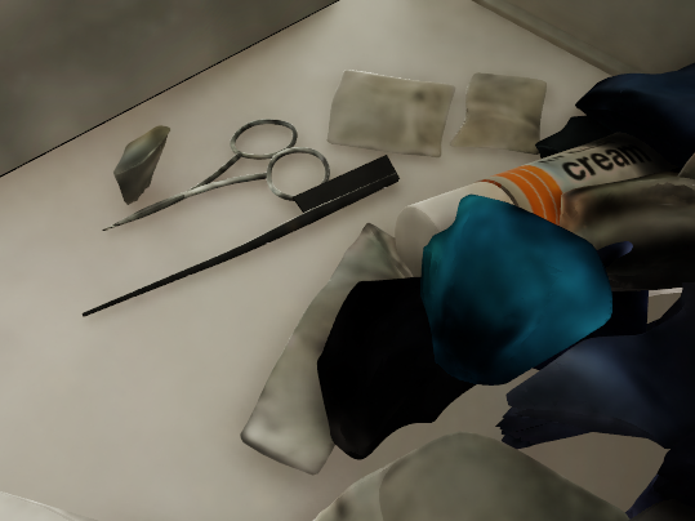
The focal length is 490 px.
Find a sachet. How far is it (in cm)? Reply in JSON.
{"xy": [382, 120], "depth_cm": 20.9}
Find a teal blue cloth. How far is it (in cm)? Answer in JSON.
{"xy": [548, 280], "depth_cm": 11.1}
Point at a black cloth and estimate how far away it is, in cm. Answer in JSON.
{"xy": [381, 324], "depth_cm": 14.5}
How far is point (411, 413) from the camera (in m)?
0.126
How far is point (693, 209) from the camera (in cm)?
13.7
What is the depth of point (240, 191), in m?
0.195
